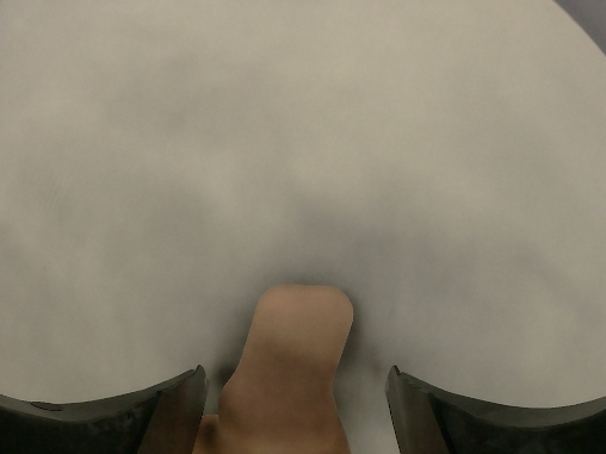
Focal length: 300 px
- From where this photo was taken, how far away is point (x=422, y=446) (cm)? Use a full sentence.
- Looking through the camera, point (x=422, y=446) is about 7.0cm away.
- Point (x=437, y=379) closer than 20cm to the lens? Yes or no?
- yes
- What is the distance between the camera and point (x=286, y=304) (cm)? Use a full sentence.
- From the viewpoint of this photo, point (x=286, y=304) is 9.9cm away.
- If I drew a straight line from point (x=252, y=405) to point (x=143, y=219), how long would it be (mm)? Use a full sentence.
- The distance separating point (x=252, y=405) and point (x=143, y=219) is roughly 91mm.
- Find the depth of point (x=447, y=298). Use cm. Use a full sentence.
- Measured from the camera, point (x=447, y=298) is 12.5cm away.
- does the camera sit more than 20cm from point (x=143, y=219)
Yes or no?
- no
